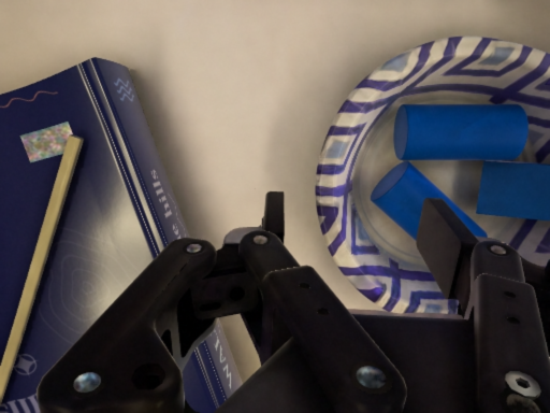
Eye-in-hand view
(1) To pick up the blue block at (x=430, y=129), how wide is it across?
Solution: about 2.9 cm
